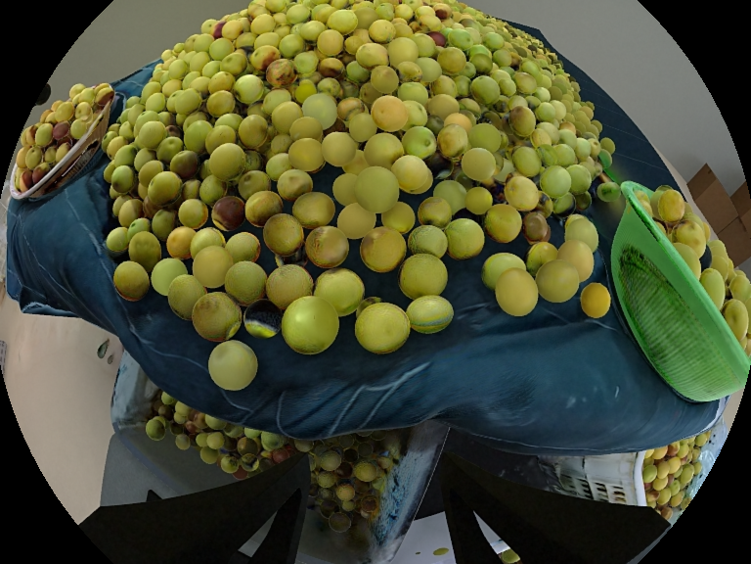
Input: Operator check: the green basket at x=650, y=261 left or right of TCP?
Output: right
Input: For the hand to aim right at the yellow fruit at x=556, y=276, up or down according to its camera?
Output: up
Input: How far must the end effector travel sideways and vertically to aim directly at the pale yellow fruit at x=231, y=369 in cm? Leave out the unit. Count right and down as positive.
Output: [-8.3, -1.7]
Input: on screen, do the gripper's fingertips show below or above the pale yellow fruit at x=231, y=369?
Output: below
